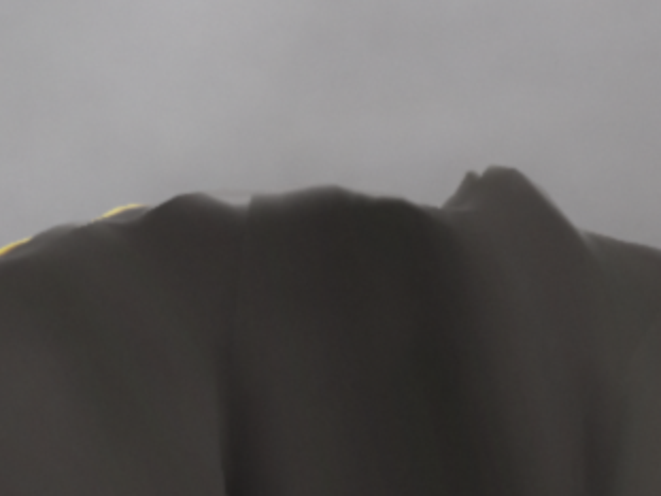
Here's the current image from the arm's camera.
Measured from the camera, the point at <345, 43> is 25.5 cm away.
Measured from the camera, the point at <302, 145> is 25.4 cm away.
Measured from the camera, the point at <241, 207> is 17.3 cm away.
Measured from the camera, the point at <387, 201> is 17.3 cm away.
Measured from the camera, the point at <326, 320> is 16.1 cm away.
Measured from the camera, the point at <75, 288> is 16.0 cm away.
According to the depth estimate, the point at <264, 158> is 25.4 cm from the camera.
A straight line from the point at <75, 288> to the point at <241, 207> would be 2.0 cm long.
